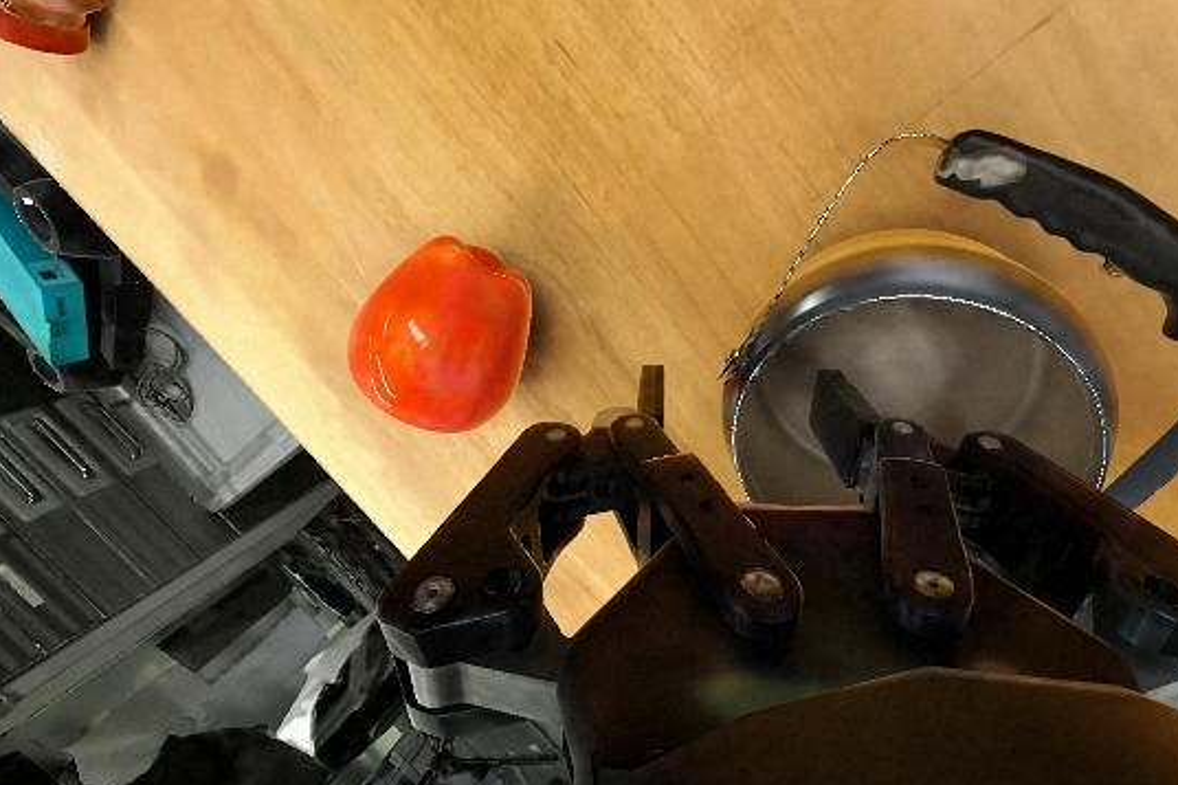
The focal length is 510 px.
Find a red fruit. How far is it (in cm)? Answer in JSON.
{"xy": [427, 335], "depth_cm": 20.0}
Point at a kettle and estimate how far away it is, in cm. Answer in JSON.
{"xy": [917, 326], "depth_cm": 19.7}
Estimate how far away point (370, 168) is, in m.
0.256
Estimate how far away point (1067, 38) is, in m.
0.152
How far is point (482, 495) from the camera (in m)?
0.096
